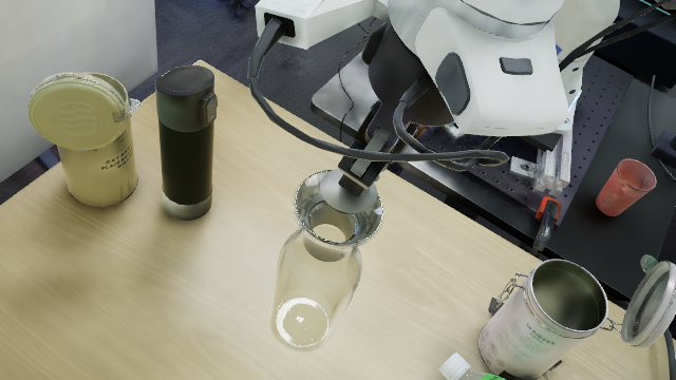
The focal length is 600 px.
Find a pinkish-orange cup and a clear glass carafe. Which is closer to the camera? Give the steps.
Pinkish-orange cup: at (631, 181), depth: about 95.5 cm
Clear glass carafe: at (297, 305), depth: about 61.9 cm
Comparison: 61.9 < 95.5
Closer to the camera: clear glass carafe
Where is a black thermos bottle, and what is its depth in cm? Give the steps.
Location: (192, 200)
Edge pixels: (161, 169), (212, 169)
Size in the image = 212 - 161 = 51 px
Actual size: about 6.0 cm
Distance from the camera = focal length * actual size / size in the image = 600 * 6.0 / 51 = 70.6 cm
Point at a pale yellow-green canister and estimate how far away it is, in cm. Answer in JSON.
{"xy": [86, 138], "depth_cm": 64.0}
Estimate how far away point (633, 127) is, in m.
1.115
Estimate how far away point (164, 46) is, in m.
2.097
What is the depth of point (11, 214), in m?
0.759
